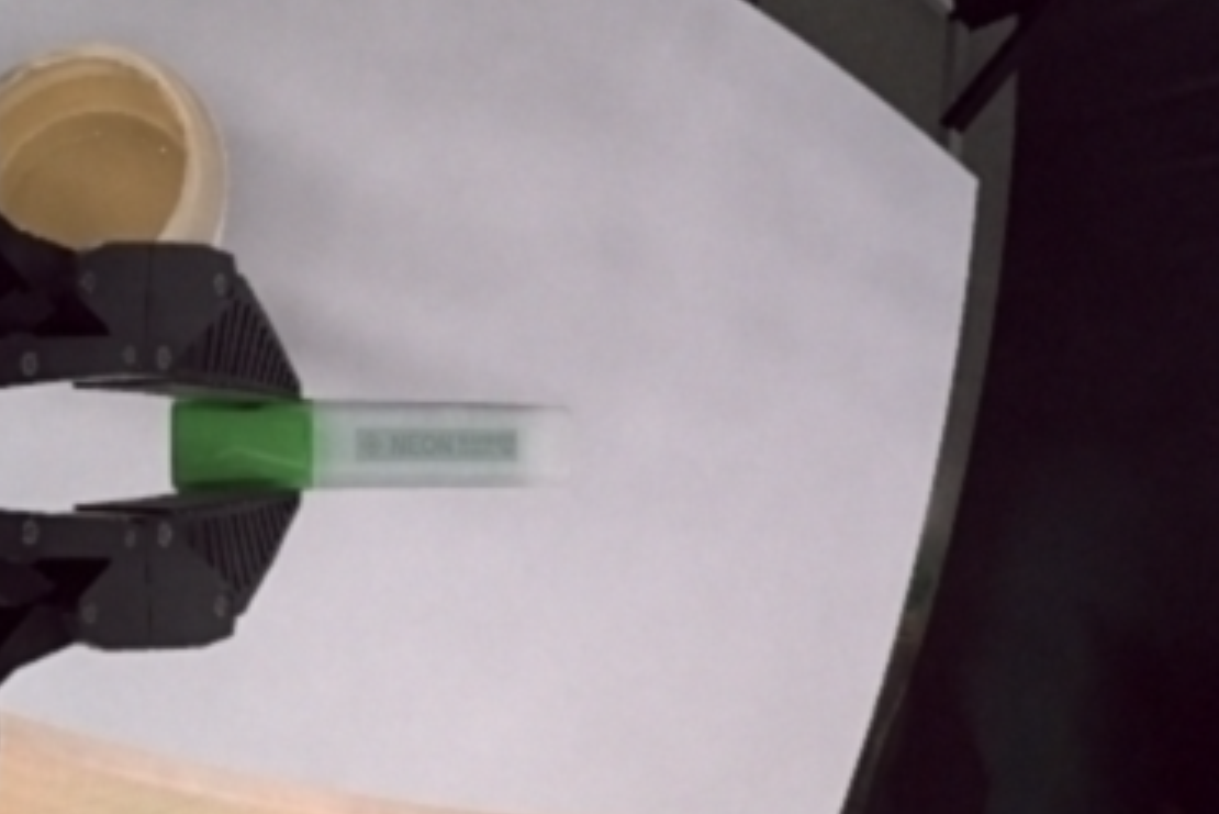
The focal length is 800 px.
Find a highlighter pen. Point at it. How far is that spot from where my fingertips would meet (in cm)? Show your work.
Where the fingertips would meet: pixel (253, 444), depth ≈ 20.3 cm
Highlighter pen: pixel (370, 463), depth ≈ 20.8 cm
Forward = object depth - fingertip depth = 20.8 - 20.3 = 0.5 cm
Right of the fingertips ≈ 3.1 cm
Down from the fingertips ≈ 0.5 cm
Distance = sqrt(forward^2 + right^2 + down^2) = sqrt(0.5^2 + 3.1^2 + 0.5^2) = 3.2 cm
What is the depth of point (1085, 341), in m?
1.262
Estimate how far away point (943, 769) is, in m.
1.245
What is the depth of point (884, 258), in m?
0.480
